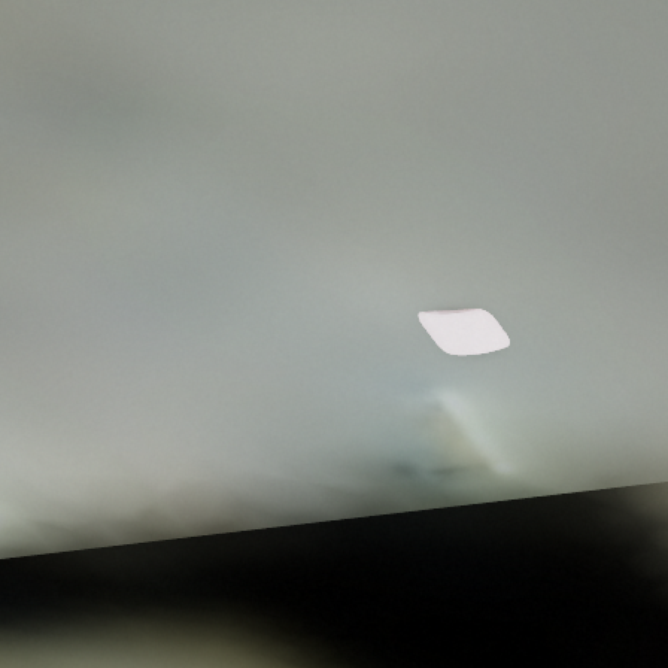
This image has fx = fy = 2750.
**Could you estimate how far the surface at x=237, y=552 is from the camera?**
1.81 m

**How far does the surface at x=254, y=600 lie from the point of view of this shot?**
1.86 m

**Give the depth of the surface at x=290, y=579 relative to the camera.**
1.83 m

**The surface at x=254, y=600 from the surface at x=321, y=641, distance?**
0.07 m

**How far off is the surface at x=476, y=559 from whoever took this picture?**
1.77 m

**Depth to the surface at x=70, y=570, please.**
1.86 m

